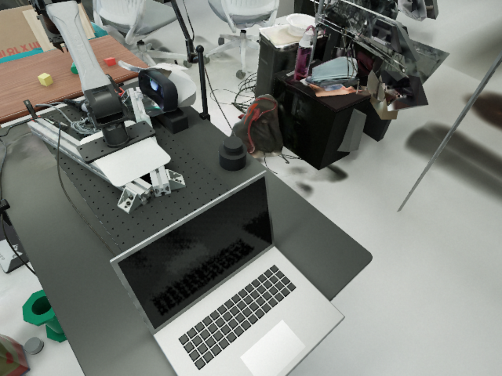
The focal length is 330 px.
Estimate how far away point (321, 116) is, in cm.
173.6
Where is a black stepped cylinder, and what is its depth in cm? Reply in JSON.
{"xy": [227, 157], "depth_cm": 88.1}
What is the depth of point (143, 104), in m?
1.005
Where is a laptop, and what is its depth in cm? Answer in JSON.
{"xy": [203, 298], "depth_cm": 65.4}
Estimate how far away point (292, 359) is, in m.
0.588
